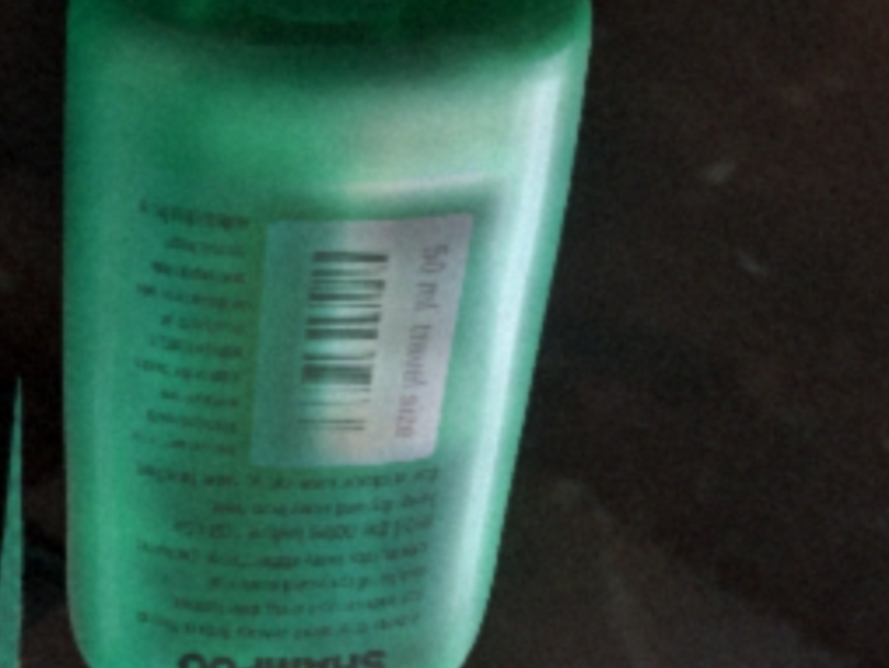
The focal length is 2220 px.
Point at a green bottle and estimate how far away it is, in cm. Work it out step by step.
Position in the image: (222, 414)
Opposite edges: (63, 315), (541, 330)
Size in the image = √((541 − 63)² + (330 − 315)²) = 478 px
True size ≈ 3.9 cm
Depth = focal length × true size ÷ size in the image = 2220 × 3.9 ÷ 478 = 18.1 cm
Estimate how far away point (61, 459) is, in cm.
21.9
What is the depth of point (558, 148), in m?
0.17
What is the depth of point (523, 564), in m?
0.23
